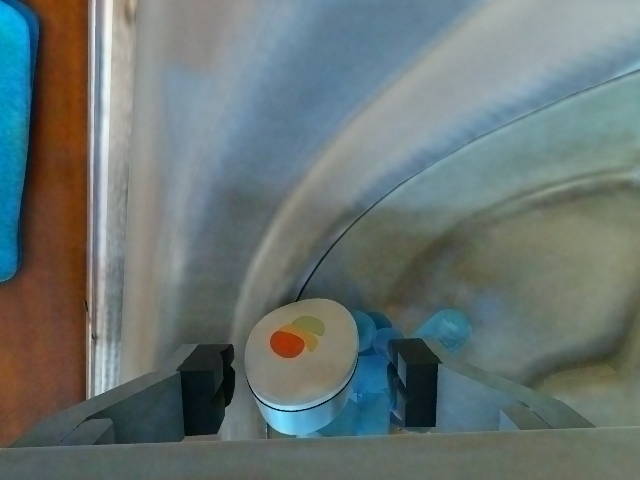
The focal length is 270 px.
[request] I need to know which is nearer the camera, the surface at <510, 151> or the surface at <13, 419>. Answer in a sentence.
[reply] Looking at the surface at <510, 151> and the surface at <13, 419>, what sits nearer the lens is the surface at <510, 151>.
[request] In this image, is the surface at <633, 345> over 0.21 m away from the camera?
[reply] no
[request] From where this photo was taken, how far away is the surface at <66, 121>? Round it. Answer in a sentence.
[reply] The picture puts the surface at <66, 121> at a depth of 0.12 m.
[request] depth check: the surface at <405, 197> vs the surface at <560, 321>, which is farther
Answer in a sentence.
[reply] Between the surface at <405, 197> and the surface at <560, 321>, the greater distance from the camera belongs to the surface at <560, 321>.
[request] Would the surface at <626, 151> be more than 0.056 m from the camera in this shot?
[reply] yes
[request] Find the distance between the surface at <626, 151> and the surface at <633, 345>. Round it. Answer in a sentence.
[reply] From the surface at <626, 151> to the surface at <633, 345> it is 0.07 m.
